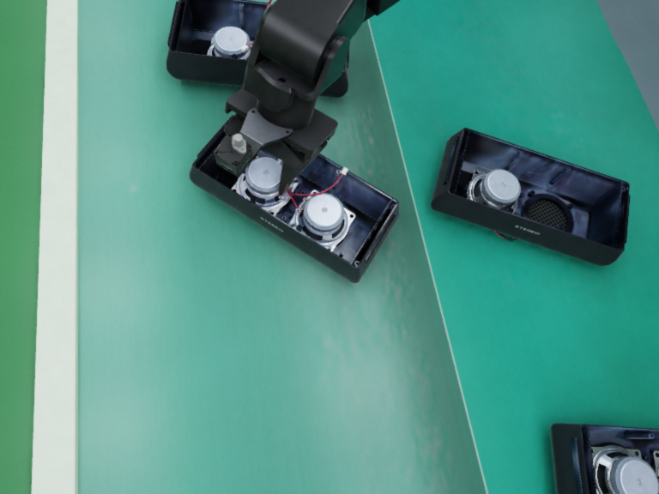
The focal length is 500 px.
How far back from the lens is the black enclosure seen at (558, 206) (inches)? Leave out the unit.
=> 25.6
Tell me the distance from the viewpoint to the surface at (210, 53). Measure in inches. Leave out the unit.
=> 25.9
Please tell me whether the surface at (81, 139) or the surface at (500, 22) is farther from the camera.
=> surface at (500, 22)
